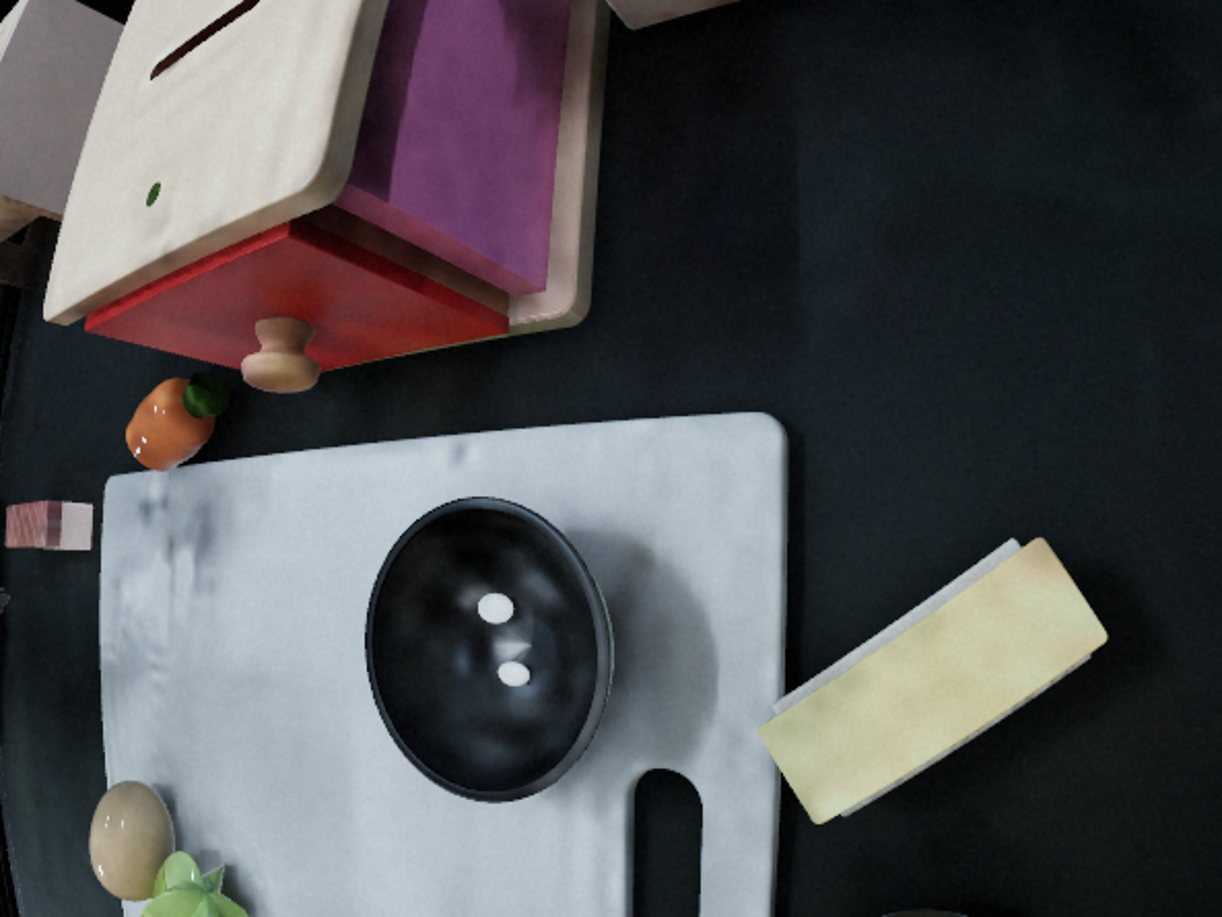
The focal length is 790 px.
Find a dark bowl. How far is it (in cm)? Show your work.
Location: (499, 575)
Endpoints: (489, 496), (489, 803)
Apparent size = 803 - 496 = 307 px
True size ~ 8.1 cm
Depth = focal length * true size / apparent size = 790 * 8.1 / 307 = 20.8 cm
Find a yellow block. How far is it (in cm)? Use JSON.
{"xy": [837, 759], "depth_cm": 16.6}
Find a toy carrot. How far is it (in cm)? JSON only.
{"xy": [159, 448], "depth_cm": 28.6}
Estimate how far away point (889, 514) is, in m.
0.197
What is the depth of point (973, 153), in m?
0.192
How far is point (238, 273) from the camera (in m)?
0.168
